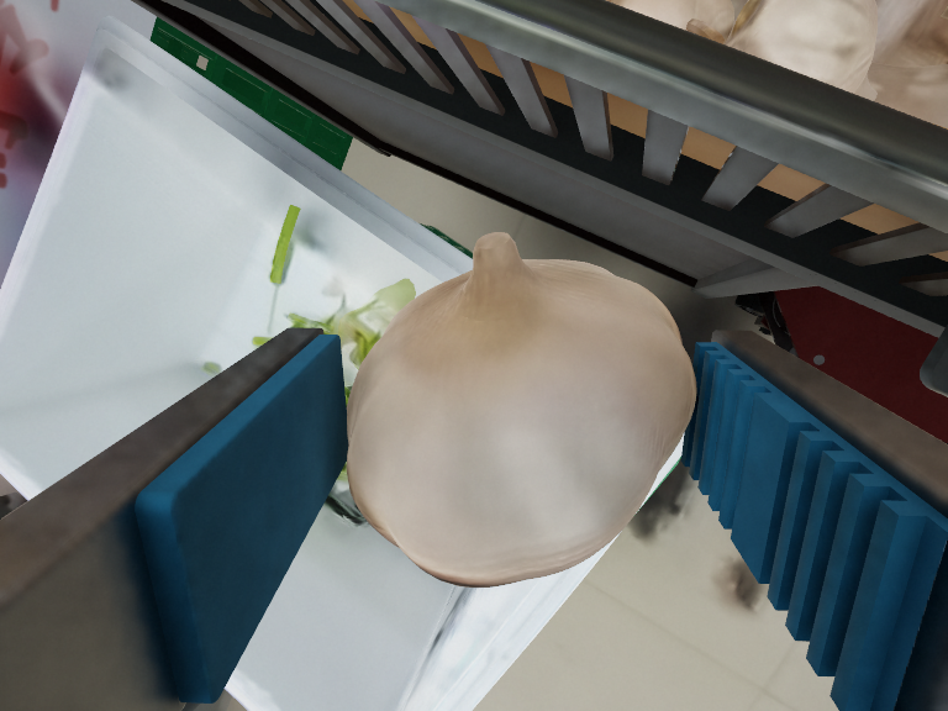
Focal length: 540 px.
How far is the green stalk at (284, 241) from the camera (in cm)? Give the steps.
Actual size ≈ 10.8 cm
Endpoints: (273, 282), (294, 206)
Size in pixels = sqrt((294 - 273)^2 + (282 - 206)^2) = 79 px
Distance = focal length * actual size / size in pixels = 540 * 10.8 / 79 = 73.8 cm
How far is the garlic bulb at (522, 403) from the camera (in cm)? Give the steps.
Actual size ≈ 5.0 cm
Endpoints: (412, 560), (613, 275)
Size in pixels = sqrt((613 - 412)^2 + (560 - 275)^2) = 349 px
Distance = focal length * actual size / size in pixels = 540 * 5.0 / 349 = 7.7 cm
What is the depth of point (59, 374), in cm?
63.4
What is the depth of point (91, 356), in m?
0.66
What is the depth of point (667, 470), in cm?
37.5
